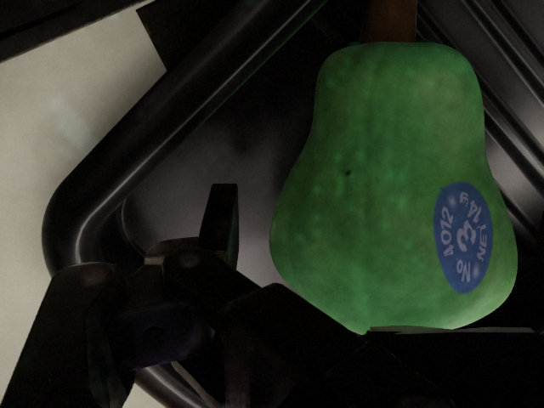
How much should the end effector move right or left, up or down, and forward or back to get to the spot at pixel (38,119)?
(A) 0.110 meters right, 0.017 meters up, 0.023 meters forward
(B) 0.110 meters left, 0.017 meters up, 0.023 meters forward
B
Robot, how far forward along the tool axis is the spot at pixel (505,191) from your fingertips?
0.020 meters.
Before approaching the spot at pixel (15,319), how far must I move horizontally and vertically to be lined up?
(A) 0.133 meters left, 0.064 meters up
(B) 0.133 meters right, 0.064 meters down
(C) 0.133 meters right, 0.064 meters up
(D) 0.133 meters left, 0.064 meters down
D
Sideways, where's the spot at pixel (505,191) compared to the fingertips?
(A) 0.046 meters right
(B) 0.046 meters left
A
I need the approach-axis distance from the fingertips to the spot at pixel (15,319).
0.022 meters.
